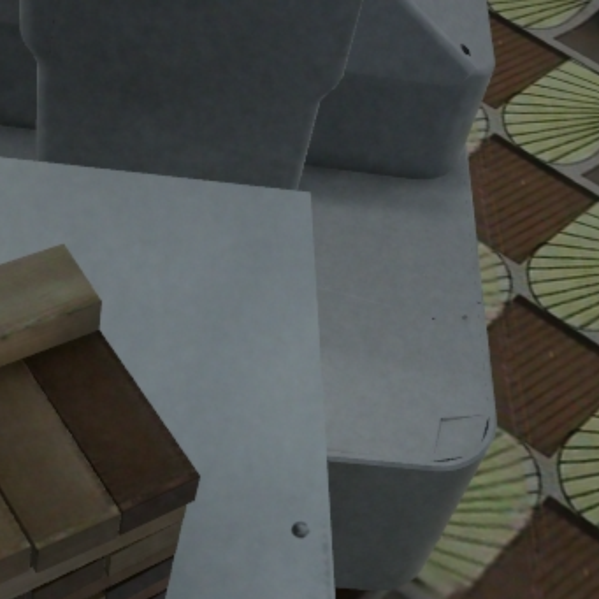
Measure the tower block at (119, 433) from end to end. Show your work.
Physical span ~ 5.4 cm
Edge pixels: (69, 340), (164, 514)
Span in pixels = sqrt((164 - 69)**2 + (514 - 340)**2) = 198 px
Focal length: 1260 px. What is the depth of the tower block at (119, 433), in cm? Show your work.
Depth = focal length * physical span / span in pixels = 1260 * 5.4 / 198 = 34.4 cm
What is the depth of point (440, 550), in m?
1.091
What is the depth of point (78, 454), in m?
0.316
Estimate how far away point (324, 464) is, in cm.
49.7
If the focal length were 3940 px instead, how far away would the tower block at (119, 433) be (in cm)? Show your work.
Depth = focal length * physical span / span in pixels = 3940 * 5.4 / 198 = 107.5 cm
